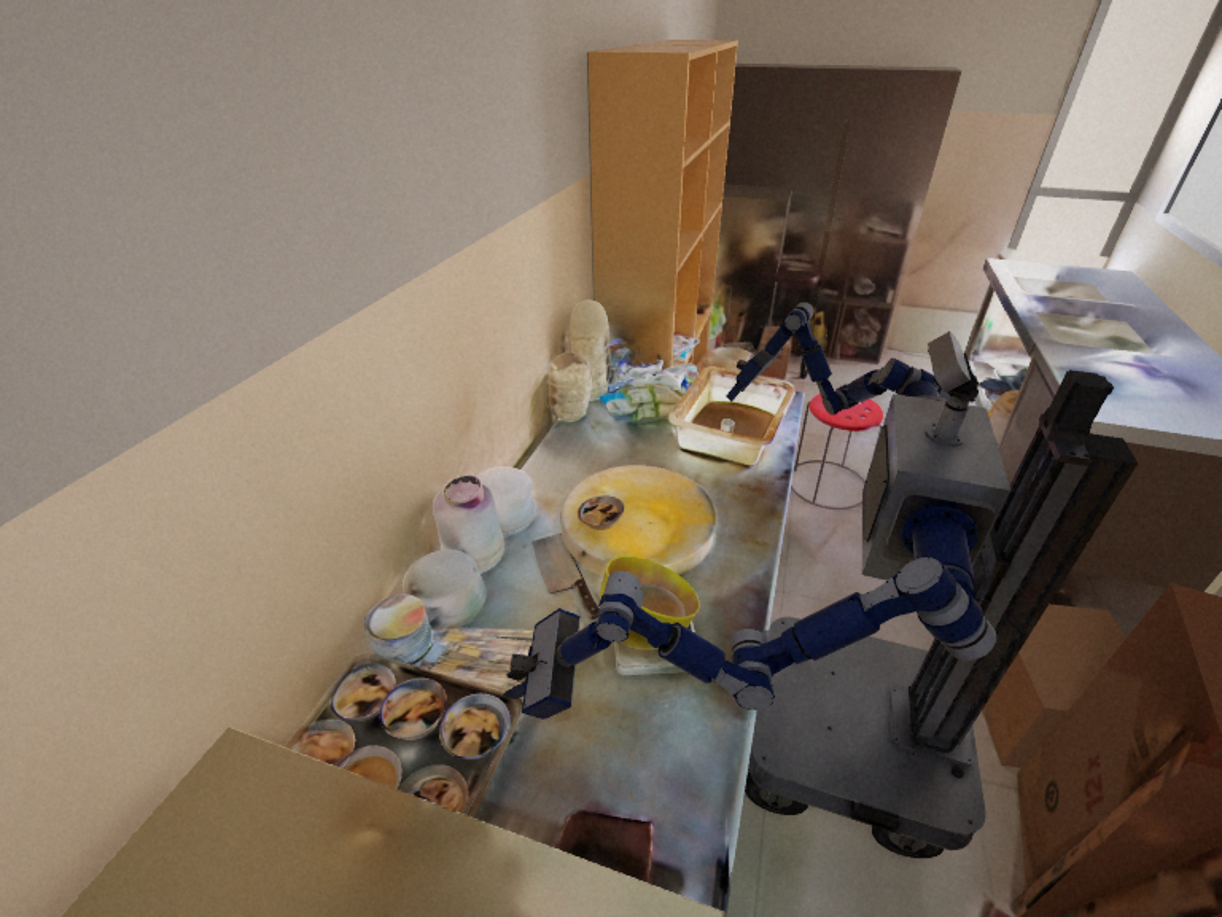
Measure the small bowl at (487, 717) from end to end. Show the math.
Actual size ≈ 12.2 cm
Edges: (453, 705), (496, 748)
Apparent size = √((496 - 453)² + (748 - 705)²) = 61 px
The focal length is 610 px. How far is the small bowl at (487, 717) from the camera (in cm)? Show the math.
Distance = focal length · actual size / apparent size = 610 · 12.2 / 61 = 122.0 cm
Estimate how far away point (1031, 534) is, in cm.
113.7
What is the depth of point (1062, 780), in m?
1.597
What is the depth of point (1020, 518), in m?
1.194
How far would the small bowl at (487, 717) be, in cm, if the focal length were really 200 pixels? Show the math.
Distance = focal length · actual size / apparent size = 200 · 12.2 / 61 = 40.0 cm
